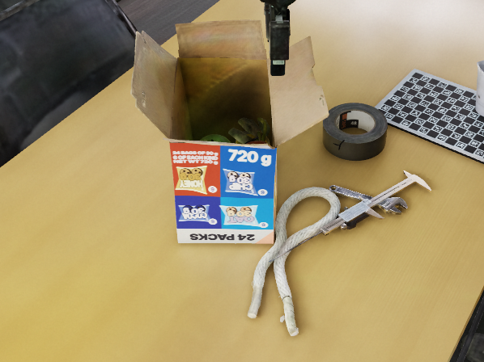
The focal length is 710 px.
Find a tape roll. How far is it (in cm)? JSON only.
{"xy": [362, 113], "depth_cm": 142.4}
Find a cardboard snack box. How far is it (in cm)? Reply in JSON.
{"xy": [241, 174], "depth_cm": 111.6}
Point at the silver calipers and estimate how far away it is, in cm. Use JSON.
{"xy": [363, 207], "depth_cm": 126.4}
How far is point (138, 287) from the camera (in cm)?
117.1
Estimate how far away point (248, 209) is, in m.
1.167
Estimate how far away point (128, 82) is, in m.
1.613
